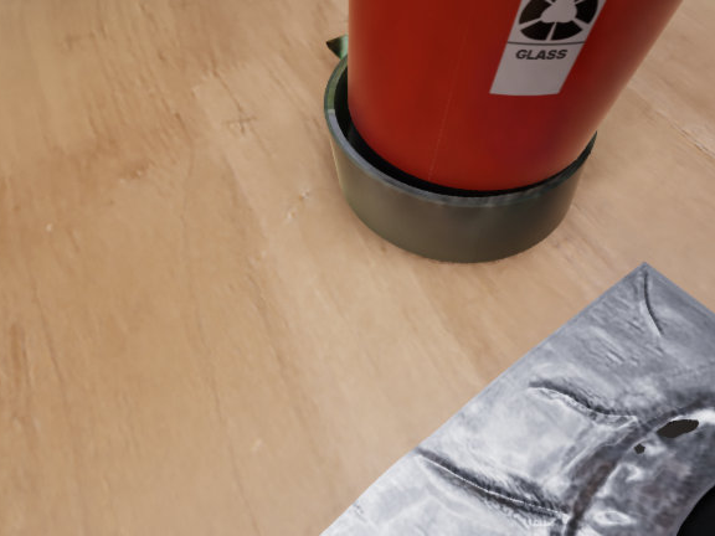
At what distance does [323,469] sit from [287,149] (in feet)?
0.352

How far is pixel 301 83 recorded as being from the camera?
174 mm

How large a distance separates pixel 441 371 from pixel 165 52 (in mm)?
174

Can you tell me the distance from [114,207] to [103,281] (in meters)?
0.028

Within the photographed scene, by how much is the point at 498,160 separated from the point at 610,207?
0.208ft

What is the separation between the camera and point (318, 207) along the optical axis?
14.5 centimetres

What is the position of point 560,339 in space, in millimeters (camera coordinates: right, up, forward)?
(56, -20, 124)

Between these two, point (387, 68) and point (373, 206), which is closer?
point (387, 68)

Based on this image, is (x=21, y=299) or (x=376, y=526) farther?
(x=21, y=299)

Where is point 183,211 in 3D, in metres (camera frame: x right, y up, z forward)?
(-0.059, 0.019, 0.143)

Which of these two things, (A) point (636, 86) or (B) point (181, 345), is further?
(A) point (636, 86)

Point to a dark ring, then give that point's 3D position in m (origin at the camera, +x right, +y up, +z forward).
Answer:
(535, 220), at (0.050, 0.014, 0.127)

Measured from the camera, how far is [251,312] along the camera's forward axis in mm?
126

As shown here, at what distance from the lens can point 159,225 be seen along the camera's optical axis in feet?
0.461

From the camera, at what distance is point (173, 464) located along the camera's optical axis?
0.106m

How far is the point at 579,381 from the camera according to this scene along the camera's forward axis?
0.118 m

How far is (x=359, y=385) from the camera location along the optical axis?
11.7cm

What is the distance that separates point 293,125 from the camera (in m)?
0.163
